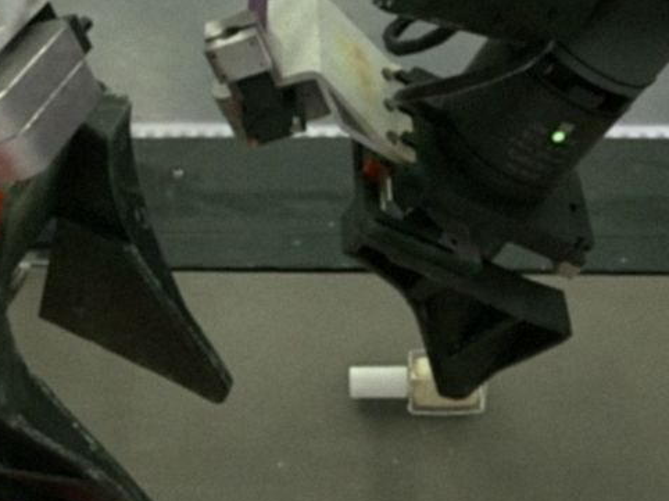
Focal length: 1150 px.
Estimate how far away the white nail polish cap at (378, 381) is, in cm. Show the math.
Physical size ≈ 2.8 cm
Edges: (349, 381), (407, 381)
Apparent size = 407 - 349 = 58 px
Distance from the camera = focal length * physical size / apparent size = 1150 * 2.8 / 58 = 55.5 cm
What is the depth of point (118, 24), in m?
0.801
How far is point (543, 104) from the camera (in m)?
0.400
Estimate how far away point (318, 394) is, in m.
0.582
